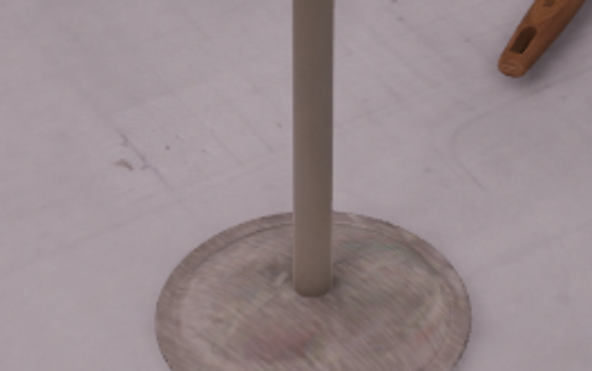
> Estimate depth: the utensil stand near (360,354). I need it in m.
about 1.18 m
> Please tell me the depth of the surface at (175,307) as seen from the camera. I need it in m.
about 1.22 m
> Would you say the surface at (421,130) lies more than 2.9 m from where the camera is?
no
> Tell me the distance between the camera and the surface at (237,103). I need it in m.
about 1.34 m
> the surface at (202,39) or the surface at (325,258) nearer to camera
the surface at (325,258)
